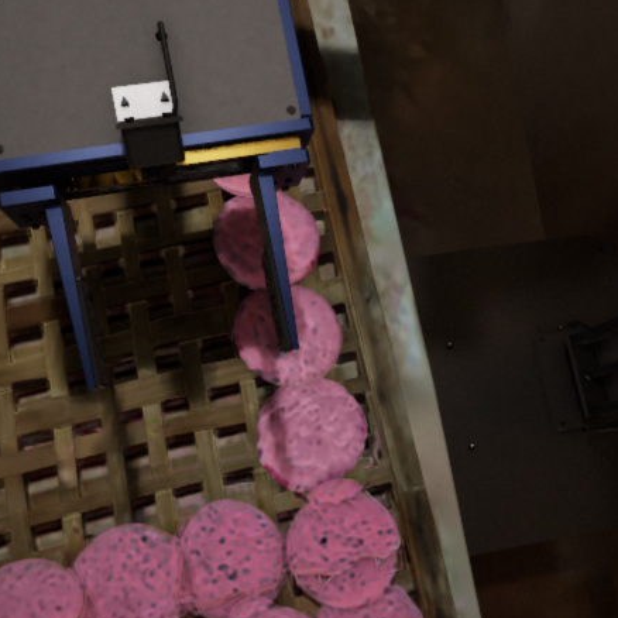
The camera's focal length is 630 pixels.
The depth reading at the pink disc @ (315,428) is 0.462 m.
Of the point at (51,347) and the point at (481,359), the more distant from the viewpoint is the point at (481,359).
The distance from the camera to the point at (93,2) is 0.299 m.
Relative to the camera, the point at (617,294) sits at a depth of 1.179 m.
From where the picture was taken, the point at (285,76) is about 0.311 m away.
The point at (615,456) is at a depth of 1.098 m.
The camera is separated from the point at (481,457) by 1.066 m.
